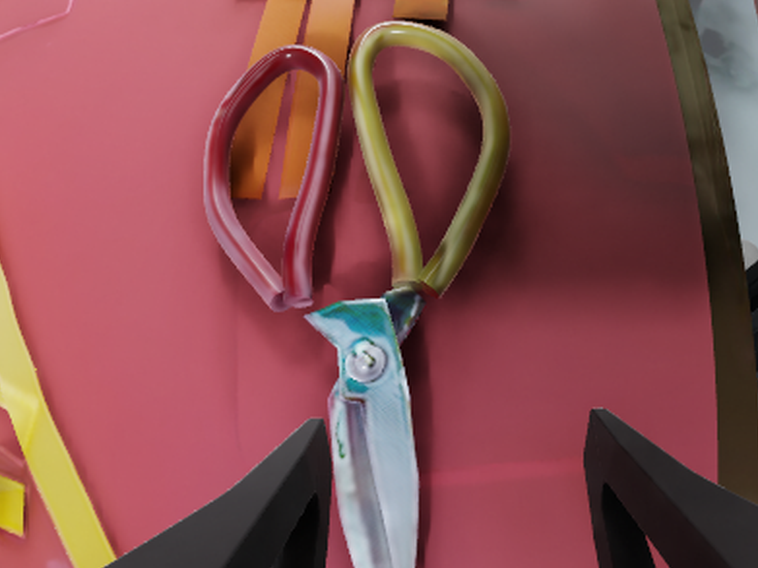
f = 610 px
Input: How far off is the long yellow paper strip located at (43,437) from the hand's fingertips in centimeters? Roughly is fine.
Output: 16 cm away.
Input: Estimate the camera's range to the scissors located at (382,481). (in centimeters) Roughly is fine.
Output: About 17 cm.
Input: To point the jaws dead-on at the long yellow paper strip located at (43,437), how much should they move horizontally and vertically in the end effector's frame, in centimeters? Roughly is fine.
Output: Shift 14 cm left and 6 cm down.
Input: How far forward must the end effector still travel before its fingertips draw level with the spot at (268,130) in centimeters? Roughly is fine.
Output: I'd say 13 cm.
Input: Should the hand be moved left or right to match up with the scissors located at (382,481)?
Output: I'm going with left.
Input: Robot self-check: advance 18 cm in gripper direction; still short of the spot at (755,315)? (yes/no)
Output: yes
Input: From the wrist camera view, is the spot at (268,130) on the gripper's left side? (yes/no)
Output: yes
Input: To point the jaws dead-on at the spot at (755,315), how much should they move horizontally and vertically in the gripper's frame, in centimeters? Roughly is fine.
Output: The gripper should go 23 cm right and 13 cm down.
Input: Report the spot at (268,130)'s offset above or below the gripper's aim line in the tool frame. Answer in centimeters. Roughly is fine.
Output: The TCP, moving up or down in the gripper frame to center on the spot at (268,130), needs to go 3 cm up.
